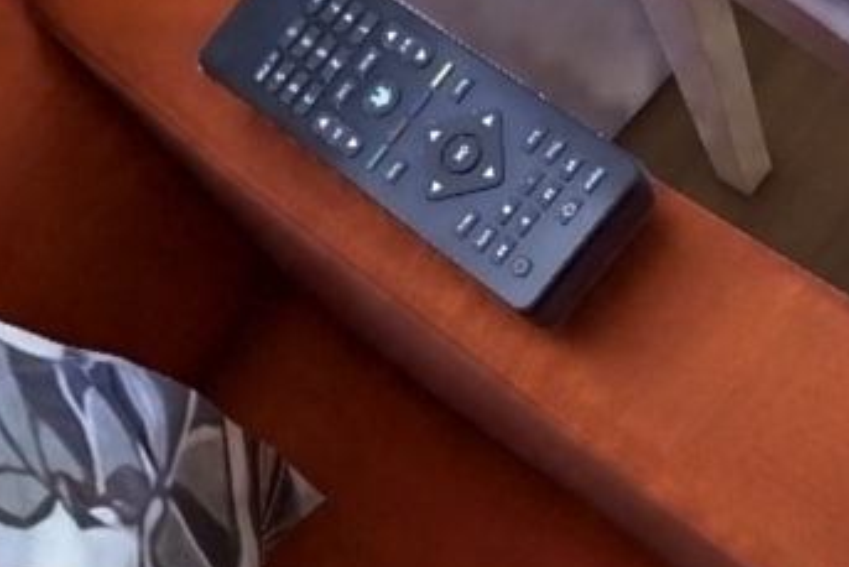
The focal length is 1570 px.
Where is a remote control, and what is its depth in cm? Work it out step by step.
Position in the image: (503, 144)
Edge pixels: (369, 202), (482, 57)
Size in pixels = √((482 - 369)² + (202 - 57)²) = 184 px
True size ≈ 5.5 cm
Depth = focal length · true size / size in pixels = 1570 · 5.5 / 184 = 46.9 cm
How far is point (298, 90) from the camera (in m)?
0.497
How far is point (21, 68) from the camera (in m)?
0.608
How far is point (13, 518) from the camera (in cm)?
48.2
